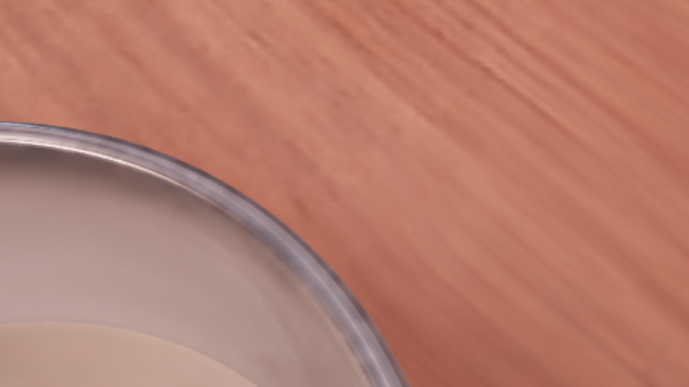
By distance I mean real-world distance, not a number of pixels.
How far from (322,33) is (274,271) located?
0.093m

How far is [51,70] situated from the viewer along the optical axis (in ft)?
0.689

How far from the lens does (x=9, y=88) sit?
0.687 feet

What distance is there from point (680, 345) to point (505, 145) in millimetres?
42

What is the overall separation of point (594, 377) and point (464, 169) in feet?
0.130

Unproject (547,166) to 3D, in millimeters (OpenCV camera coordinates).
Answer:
(30, -4, 176)

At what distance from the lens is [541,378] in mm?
155

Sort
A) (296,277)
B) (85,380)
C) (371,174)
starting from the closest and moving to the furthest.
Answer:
1. (296,277)
2. (85,380)
3. (371,174)

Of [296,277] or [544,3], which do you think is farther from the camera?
[544,3]

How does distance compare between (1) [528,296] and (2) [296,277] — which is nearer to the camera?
(2) [296,277]

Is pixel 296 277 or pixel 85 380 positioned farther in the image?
pixel 85 380

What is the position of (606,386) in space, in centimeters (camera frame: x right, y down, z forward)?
(3.3, 2.5, 15.3)

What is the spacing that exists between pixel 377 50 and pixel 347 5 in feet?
0.041

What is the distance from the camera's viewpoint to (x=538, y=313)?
0.161 metres

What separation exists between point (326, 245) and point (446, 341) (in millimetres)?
25

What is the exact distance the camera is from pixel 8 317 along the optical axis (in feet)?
0.500

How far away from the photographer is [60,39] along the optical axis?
0.703 ft

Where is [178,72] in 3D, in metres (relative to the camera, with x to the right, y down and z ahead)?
(-0.028, -0.020, 0.203)

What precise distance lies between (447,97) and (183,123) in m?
0.043

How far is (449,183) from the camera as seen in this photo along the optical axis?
178 millimetres

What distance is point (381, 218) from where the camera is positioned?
176 millimetres

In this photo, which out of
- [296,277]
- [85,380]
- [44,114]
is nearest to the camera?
[296,277]

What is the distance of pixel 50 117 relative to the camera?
203 millimetres
